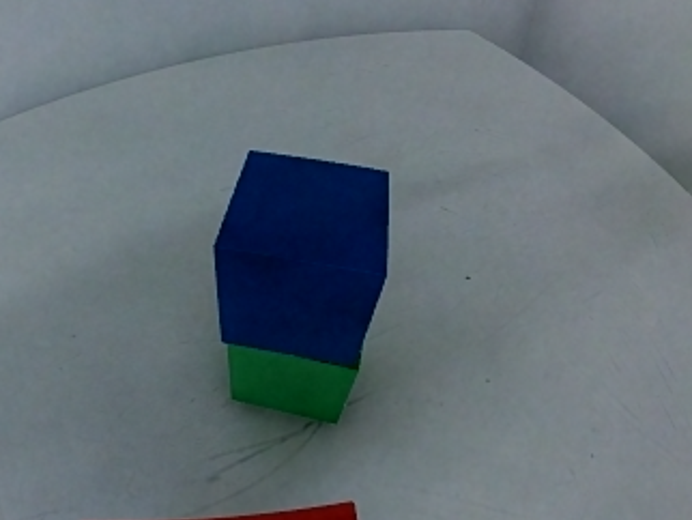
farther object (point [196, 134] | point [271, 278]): point [196, 134]
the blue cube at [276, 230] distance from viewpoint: 13.9 centimeters
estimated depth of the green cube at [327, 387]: 18.1 centimeters
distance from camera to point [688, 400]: 25.4 centimeters
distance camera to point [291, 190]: 15.3 centimeters
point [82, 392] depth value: 19.2 centimeters
